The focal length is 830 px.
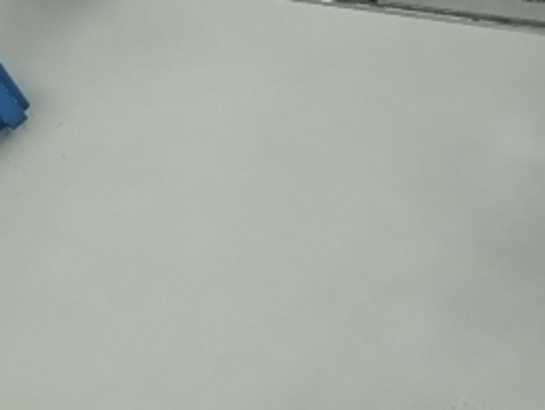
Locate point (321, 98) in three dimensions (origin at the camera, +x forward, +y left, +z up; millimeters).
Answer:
(644, -39, 81)

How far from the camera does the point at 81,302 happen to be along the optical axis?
58.9 centimetres

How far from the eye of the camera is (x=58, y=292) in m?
0.604

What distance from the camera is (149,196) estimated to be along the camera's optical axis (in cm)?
63.7

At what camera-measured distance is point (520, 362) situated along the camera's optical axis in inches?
17.33

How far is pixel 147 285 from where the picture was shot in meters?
0.578

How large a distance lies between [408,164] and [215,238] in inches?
5.65

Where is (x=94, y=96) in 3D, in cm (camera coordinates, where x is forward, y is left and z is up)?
(74.7, 15.0, 9.2)

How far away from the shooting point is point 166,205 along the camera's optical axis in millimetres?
625

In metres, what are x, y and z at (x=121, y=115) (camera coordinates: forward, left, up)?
(0.715, 0.122, 0.073)

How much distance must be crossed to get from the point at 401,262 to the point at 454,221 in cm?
4.4

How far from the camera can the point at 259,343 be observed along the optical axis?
51.2cm

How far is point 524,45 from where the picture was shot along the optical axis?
60.5 centimetres

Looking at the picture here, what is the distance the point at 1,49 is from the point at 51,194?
239 millimetres

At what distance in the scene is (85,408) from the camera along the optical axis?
527mm
